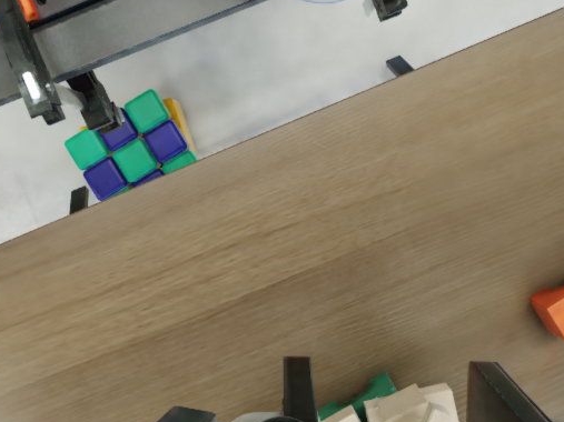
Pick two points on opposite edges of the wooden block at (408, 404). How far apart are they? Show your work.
Real size: about 3.0 cm
Edges: (382, 418), (424, 397)
Apparent size = sqrt((424 - 382)^2 + (418 - 397)^2) = 47 px
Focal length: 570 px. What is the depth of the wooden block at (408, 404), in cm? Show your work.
Depth = focal length * real size / apparent size = 570 * 3.0 / 47 = 36.4 cm
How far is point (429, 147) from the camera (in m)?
0.427
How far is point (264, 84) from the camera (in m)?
1.118
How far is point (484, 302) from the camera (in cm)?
43.1
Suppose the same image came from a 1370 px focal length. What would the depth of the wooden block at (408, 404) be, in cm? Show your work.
Depth = focal length * real size / apparent size = 1370 * 3.0 / 47 = 87.4 cm
